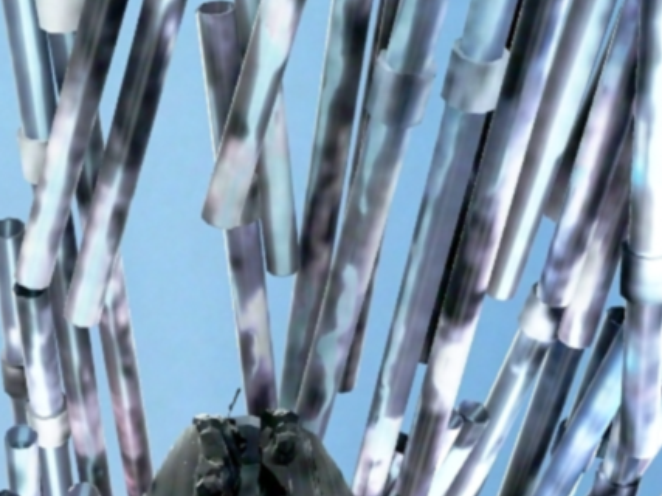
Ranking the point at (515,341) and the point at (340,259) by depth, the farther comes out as the point at (515,341).
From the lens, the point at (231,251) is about 0.103m away.
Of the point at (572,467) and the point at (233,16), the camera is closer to the point at (233,16).
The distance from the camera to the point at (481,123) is 0.088m.
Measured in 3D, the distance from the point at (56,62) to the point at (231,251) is 0.023m.
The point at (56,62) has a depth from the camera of 0.091m.
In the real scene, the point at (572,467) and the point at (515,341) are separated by 0.013m, point to point.
